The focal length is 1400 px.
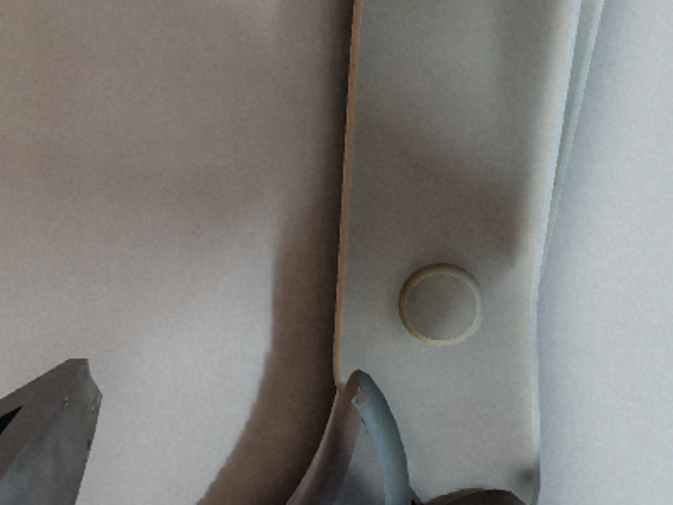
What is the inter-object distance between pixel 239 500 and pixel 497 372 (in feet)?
0.109

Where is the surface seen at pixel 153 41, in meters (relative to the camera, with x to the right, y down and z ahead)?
(-0.017, -0.020, 0.133)

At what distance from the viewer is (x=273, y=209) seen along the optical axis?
0.137 m

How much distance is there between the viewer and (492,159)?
12.4 centimetres

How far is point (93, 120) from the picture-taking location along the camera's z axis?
135mm

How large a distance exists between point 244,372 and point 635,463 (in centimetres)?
4.1

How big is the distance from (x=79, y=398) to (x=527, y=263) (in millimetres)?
43

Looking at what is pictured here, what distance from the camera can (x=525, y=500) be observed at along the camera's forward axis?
13.4 cm

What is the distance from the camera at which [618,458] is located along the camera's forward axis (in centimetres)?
14.3

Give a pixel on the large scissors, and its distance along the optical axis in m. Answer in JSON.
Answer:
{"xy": [428, 317], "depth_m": 0.128}

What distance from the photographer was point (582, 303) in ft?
0.452

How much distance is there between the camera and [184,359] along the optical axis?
0.467ft

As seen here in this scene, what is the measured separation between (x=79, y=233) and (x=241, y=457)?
2.8 centimetres

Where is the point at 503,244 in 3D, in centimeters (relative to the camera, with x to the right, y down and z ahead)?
(1.5, -0.1, 12.7)

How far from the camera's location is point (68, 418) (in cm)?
10.2
